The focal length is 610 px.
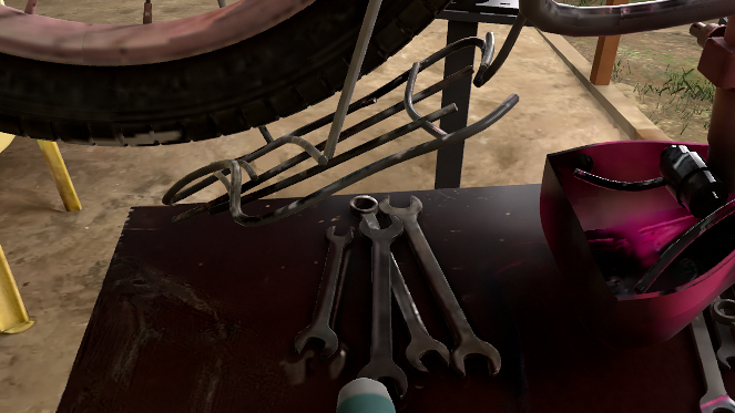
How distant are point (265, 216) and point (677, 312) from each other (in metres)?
0.207

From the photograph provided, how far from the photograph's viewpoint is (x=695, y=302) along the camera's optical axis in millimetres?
299

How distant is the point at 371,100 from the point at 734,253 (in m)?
0.208

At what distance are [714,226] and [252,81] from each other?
285mm

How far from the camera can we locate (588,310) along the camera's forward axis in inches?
13.03

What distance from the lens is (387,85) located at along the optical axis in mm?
367

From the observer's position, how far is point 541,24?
26.4 centimetres

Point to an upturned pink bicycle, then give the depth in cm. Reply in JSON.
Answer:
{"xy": [734, 202], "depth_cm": 31.9}

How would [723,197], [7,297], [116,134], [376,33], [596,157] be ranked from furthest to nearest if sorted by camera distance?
1. [7,297]
2. [596,157]
3. [723,197]
4. [116,134]
5. [376,33]

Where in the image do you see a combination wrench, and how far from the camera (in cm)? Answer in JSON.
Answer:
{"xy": [419, 338], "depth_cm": 35.2}

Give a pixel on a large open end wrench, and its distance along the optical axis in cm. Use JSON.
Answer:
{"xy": [490, 353], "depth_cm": 34.2}

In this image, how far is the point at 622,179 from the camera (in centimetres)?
40.3

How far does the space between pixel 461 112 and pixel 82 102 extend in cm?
72.4

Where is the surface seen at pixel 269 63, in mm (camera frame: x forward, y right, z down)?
(271, -43, -63)

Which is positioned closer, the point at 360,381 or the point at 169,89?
the point at 169,89

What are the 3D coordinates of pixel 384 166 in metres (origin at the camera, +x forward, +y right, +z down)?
(0.283, 0.008, -0.018)

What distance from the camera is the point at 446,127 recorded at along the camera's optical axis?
3.152 ft

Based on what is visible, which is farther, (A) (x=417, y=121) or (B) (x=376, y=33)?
(A) (x=417, y=121)

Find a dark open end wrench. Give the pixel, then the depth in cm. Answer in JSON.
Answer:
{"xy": [379, 350], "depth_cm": 34.3}

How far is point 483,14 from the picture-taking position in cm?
83.2

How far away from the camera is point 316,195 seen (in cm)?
29.1
